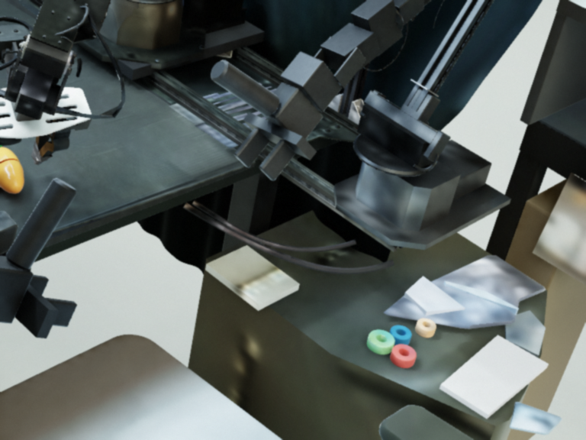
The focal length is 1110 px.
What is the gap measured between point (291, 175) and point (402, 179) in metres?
0.18

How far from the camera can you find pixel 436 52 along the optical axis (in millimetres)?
1327

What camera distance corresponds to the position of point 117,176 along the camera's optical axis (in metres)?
1.41

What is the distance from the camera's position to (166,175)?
1.43 metres

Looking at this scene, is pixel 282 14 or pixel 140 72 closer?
pixel 140 72

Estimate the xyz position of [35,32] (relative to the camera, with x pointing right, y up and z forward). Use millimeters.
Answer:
(-266, 193, 1145)

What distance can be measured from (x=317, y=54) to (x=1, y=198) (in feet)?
1.40

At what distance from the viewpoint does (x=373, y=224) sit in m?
1.37

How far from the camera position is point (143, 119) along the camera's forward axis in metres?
1.53

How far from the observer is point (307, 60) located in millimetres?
1151

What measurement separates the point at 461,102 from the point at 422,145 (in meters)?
0.27

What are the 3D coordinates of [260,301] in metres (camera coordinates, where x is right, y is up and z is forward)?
(-0.046, -0.116, 1.578)

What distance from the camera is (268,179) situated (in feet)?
5.64

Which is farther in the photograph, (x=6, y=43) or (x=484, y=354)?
(x=484, y=354)

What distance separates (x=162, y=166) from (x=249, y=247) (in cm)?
28.1

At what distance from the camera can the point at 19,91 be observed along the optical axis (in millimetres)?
1179

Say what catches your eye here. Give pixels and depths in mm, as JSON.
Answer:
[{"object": "white board", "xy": [502, 377], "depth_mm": 1543}, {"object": "red ring", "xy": [404, 357], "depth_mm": 1528}, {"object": "light green ring", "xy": [378, 339], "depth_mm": 1564}, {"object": "flat off-white slab", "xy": [264, 279], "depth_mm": 1620}]

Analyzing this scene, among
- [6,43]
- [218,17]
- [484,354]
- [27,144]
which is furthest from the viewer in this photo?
[218,17]
